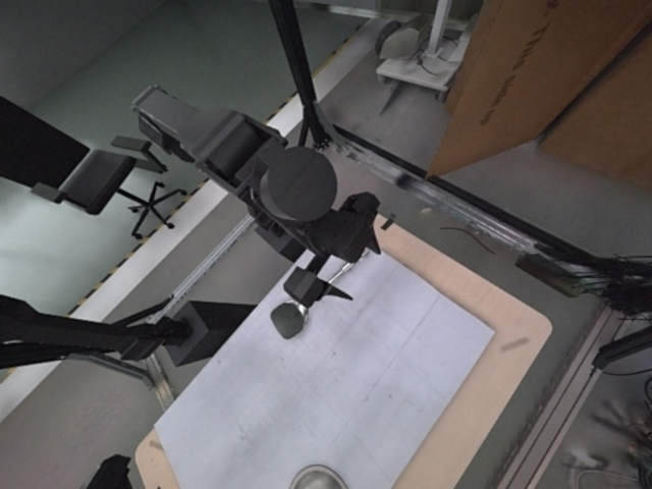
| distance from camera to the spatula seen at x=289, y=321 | 20.8 inches |
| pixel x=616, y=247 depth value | 38.1 inches |
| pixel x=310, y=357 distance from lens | 20.0 inches |
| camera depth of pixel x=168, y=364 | 50.4 inches |
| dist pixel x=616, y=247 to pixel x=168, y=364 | 105.6 inches |
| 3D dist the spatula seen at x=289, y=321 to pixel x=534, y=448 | 45.7 inches |
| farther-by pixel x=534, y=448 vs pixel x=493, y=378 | 13.5 inches |
